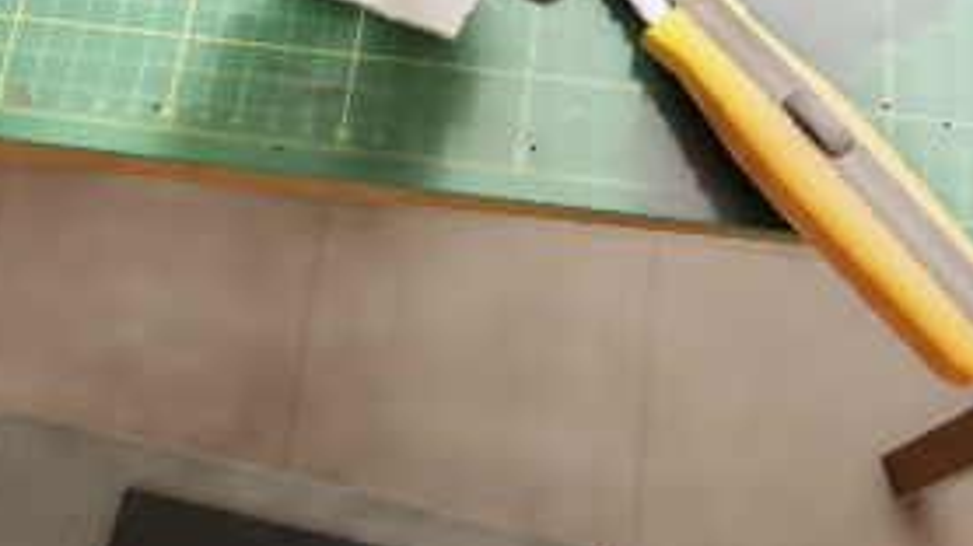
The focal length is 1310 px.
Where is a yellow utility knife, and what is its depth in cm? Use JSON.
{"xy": [908, 260], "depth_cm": 32.4}
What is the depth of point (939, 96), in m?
0.36
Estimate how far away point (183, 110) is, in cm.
36.7
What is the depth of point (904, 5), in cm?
37.1
